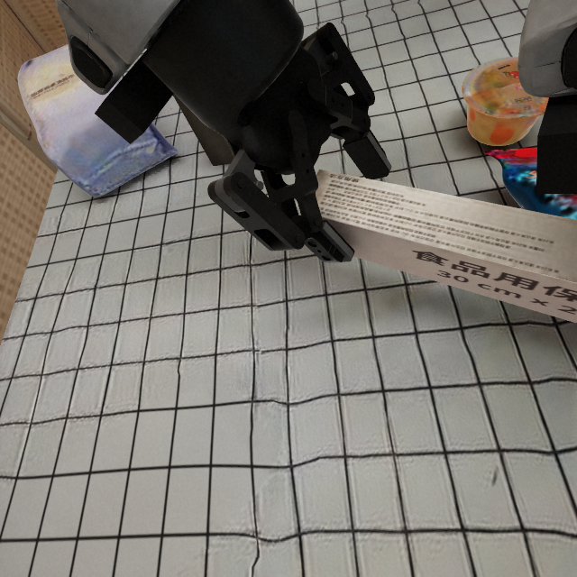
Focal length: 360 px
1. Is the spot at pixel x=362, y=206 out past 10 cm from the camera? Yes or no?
Yes
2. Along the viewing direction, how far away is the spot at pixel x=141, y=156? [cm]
45.9 cm
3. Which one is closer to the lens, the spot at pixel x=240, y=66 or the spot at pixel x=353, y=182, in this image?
The spot at pixel x=240, y=66
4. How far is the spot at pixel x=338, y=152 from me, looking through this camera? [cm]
43.6 cm
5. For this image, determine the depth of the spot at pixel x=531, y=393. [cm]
27.9 cm
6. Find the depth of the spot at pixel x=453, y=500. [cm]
25.9 cm
